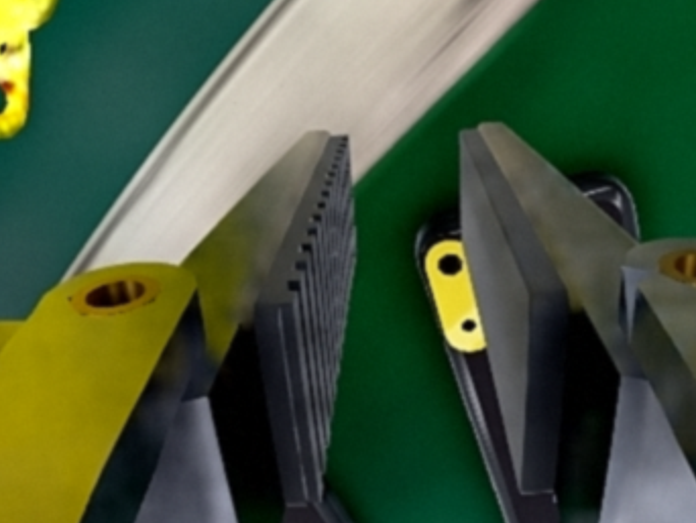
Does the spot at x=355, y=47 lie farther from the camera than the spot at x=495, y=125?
yes
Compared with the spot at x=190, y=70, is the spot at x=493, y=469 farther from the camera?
yes
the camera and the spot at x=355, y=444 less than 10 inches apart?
yes
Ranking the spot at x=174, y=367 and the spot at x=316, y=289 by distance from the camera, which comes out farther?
the spot at x=316, y=289
